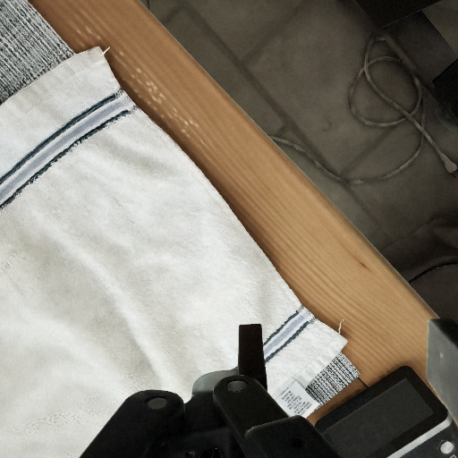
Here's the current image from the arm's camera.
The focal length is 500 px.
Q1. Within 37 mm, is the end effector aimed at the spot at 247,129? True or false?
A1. False

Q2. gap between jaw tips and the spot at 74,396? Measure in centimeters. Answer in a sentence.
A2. Right now, the spot at 74,396 is 30.6 cm from the gripper tips.

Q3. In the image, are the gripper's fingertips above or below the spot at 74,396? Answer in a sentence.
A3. In the image, the gripper's fingertips are above the spot at 74,396.

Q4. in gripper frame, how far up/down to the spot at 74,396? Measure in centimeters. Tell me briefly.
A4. It's 14.5 cm down in the gripper's frame.

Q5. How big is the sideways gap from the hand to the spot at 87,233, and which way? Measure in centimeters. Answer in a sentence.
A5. Relative to the jaws, the side-to-side position of the spot at 87,233 is 15.0 cm to the left.

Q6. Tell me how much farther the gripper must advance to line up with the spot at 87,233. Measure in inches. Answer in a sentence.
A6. Along the tool axis, the spot at 87,233 sits beyond the tool tip by 8.1 in.

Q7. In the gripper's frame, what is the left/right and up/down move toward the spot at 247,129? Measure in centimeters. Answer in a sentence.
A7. Move the gripper 3.1 cm to the left and 6.7 cm up.

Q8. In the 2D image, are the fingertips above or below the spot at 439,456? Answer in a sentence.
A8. In the 2D image, the fingertips are above the spot at 439,456.

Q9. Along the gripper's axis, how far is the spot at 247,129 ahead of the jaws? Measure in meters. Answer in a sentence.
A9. In the gripper's forward direction, the gap from the tips to the spot at 247,129 measures 0.230 m.

